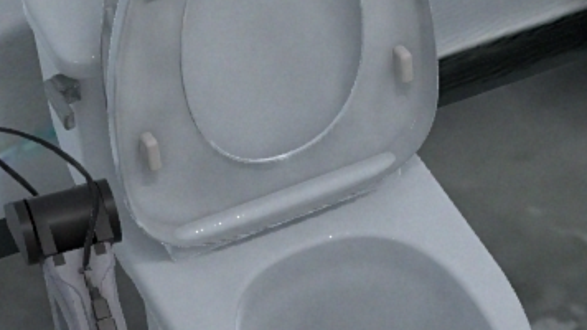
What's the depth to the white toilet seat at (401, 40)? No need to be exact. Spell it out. Two hundred twenty-one centimetres
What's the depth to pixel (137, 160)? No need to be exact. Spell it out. Two hundred thirteen centimetres
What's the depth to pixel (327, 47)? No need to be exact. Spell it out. Two hundred twenty-one centimetres
